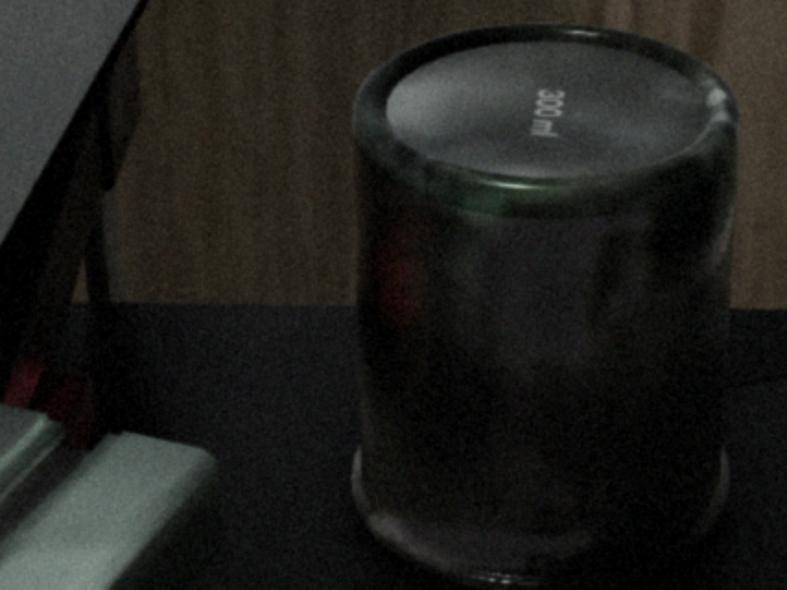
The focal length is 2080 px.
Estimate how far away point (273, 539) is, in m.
0.333
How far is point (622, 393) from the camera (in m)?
0.310
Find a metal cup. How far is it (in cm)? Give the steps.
Position in the image: (599, 349)
Endpoints: (356, 306), (729, 306)
Apparent span = 729 - 356 = 373 px
True span ≈ 5.7 cm
Depth = focal length × true span / apparent span = 2080 × 5.7 / 373 = 31.8 cm
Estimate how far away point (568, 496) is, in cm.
31.5
